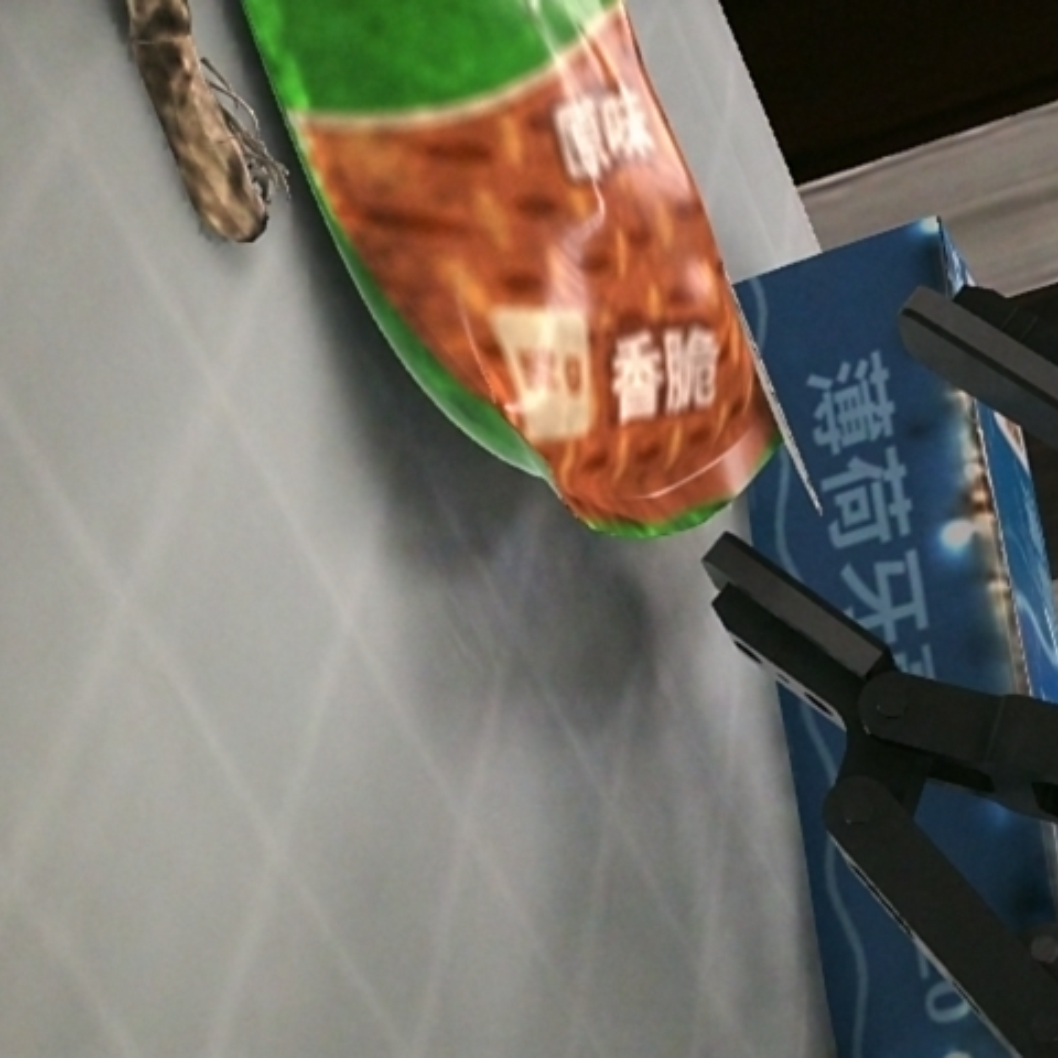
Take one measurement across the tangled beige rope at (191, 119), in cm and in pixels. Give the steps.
Actual size ≈ 1.1 cm
Edge pixels: (165, 135), (235, 93)
Size in pixels = √((235 - 165)² + (135 - 93)²) = 82 px
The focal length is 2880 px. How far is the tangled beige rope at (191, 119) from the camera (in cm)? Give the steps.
Depth = focal length · actual size / size in pixels = 2880 · 1.1 / 82 = 38.6 cm
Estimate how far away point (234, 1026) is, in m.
0.33
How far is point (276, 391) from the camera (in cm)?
38.8
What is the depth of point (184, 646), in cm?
34.2
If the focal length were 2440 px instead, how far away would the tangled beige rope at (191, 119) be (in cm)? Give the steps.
Depth = focal length · actual size / size in pixels = 2440 · 1.1 / 82 = 32.7 cm
